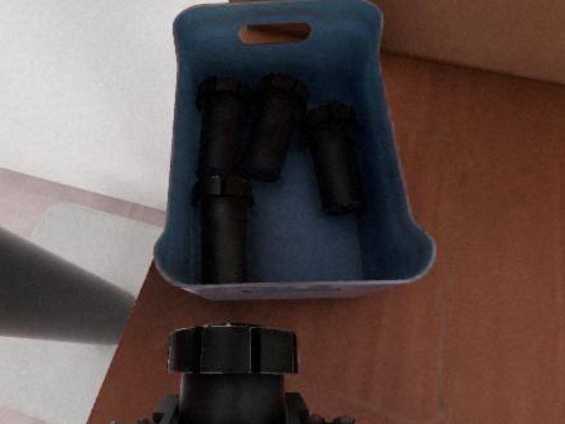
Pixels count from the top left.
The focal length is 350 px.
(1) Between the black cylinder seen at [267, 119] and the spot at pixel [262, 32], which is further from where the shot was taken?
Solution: The spot at pixel [262, 32].
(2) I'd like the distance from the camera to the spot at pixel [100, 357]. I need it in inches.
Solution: ~28.0 in.
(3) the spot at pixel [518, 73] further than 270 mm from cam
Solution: Yes.
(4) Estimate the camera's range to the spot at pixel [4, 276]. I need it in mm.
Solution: ~342 mm.
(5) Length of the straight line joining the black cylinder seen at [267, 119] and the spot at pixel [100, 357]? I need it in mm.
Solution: ~686 mm.
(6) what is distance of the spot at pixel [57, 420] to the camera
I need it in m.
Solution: ~0.659 m.
